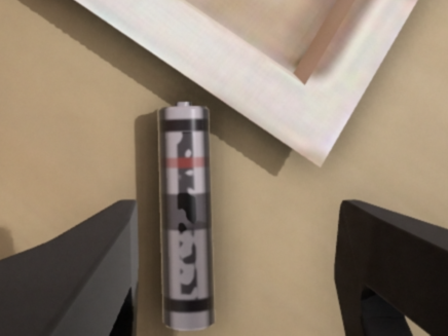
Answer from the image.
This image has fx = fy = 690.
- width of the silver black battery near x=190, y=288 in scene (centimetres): 1
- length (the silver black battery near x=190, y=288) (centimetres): 4
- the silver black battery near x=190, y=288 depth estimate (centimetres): 13
